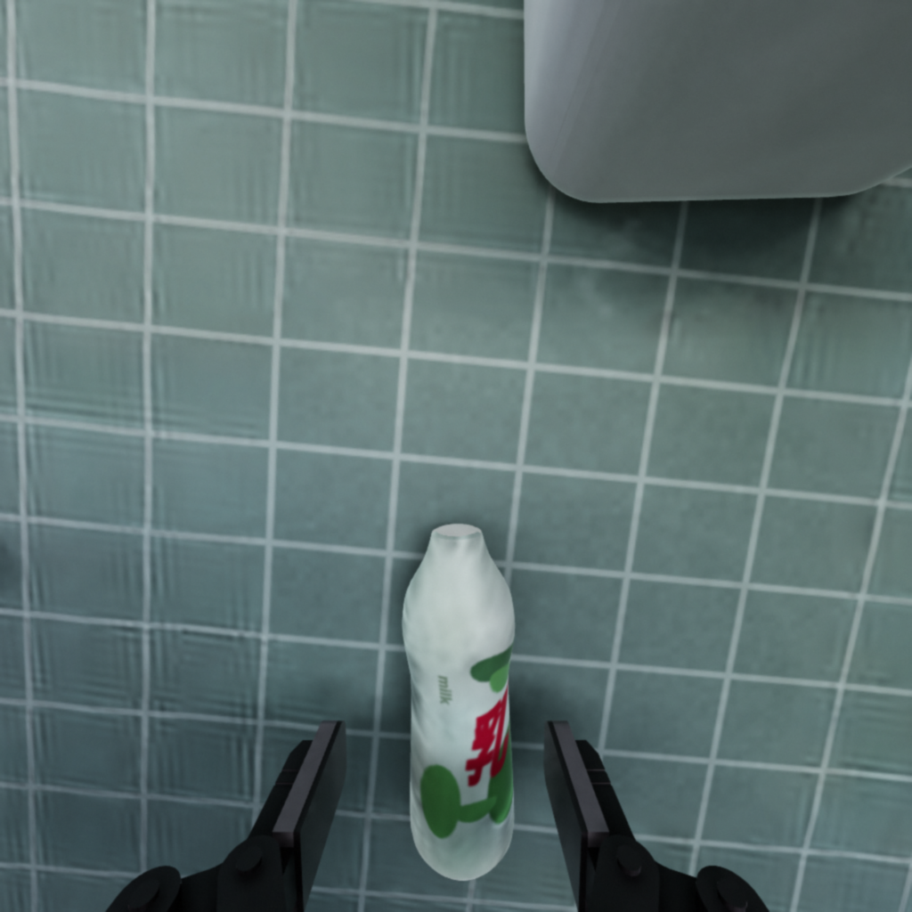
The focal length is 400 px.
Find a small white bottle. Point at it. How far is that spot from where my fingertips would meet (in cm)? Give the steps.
Where the fingertips would meet: pixel (445, 744), depth ≈ 13.1 cm
Small white bottle: pixel (457, 687), depth ≈ 12.3 cm
Forward = object depth − fingertip depth = 12.3 − 13.1 = -0.8 cm
Right of the fingertips ≈ 0.4 cm
Down from the fingertips ≈ -2.4 cm
Total distance = √(forward² + right² + down²) = √((-0.8)² + 0.4² + (-2.4)²) = 2.6 cm
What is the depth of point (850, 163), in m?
0.115
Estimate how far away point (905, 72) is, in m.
0.083
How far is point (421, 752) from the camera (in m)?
0.132
